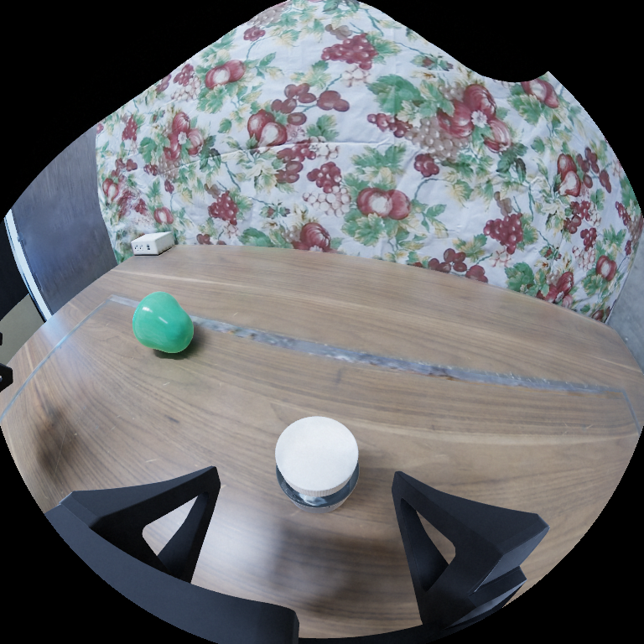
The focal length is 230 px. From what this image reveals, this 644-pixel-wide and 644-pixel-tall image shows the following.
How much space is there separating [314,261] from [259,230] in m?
0.162

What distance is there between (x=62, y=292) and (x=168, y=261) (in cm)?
146.8

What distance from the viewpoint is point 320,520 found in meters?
0.121

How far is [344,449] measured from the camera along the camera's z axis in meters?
0.092

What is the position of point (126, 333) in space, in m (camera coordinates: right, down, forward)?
(-0.299, 0.017, 0.267)

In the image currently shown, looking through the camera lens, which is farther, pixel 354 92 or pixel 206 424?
pixel 354 92

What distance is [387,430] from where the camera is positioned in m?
0.178

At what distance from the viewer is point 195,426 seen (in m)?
0.174

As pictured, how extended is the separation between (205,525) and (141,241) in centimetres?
70.6

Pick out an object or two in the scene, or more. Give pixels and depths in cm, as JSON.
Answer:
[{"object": "green fruit", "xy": [168, 327], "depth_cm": 21.0}, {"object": "white power strip box", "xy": [163, 242], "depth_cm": 51.5}]

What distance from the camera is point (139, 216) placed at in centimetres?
51.7

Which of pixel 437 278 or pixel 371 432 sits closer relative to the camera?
pixel 371 432

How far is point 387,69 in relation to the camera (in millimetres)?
206

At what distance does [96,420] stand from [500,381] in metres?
0.459

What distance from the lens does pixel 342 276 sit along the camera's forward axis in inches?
15.23

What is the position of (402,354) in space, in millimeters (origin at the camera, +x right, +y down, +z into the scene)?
(89, 36, 247)

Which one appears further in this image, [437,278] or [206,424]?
[437,278]

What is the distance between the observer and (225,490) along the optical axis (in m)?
0.133
